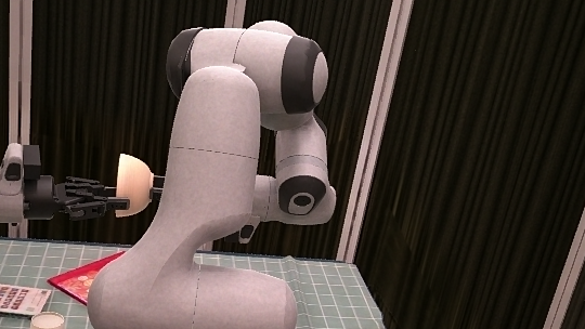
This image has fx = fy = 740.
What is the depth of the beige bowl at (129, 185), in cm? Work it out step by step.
Actual span ≈ 10.5 cm
Opposite edges: (131, 215), (137, 158)
Apparent span = √((137 − 131)² + (215 − 158)²) = 57 px
Depth = focal length × actual span / apparent span = 740 × 10.5 / 57 = 136.3 cm
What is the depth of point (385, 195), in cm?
194.4
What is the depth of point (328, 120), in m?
1.988
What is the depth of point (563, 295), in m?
1.984
